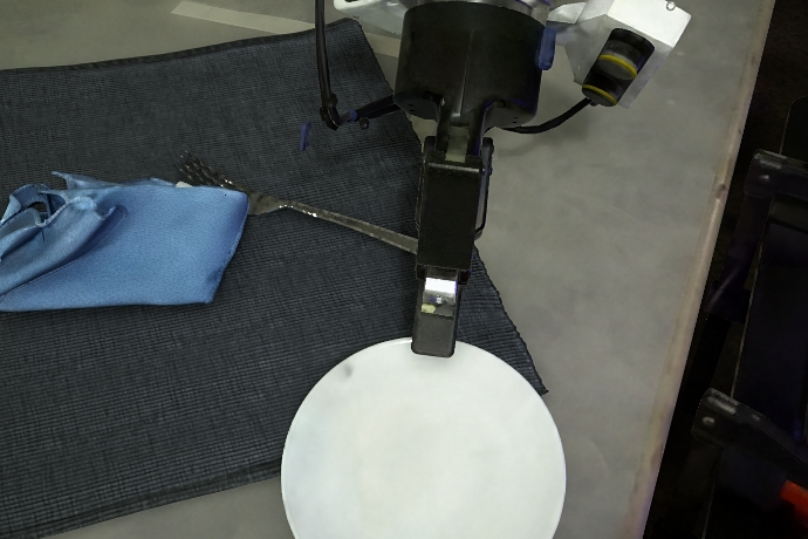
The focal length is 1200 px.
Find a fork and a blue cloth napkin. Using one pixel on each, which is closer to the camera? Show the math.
Fork: pixel (259, 209), depth ≈ 81.7 cm
Blue cloth napkin: pixel (70, 244), depth ≈ 70.6 cm
Compare the depths: 70.6 < 81.7
Answer: blue cloth napkin
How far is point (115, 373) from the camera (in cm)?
71.1
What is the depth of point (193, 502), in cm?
65.0
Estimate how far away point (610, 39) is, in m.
0.59
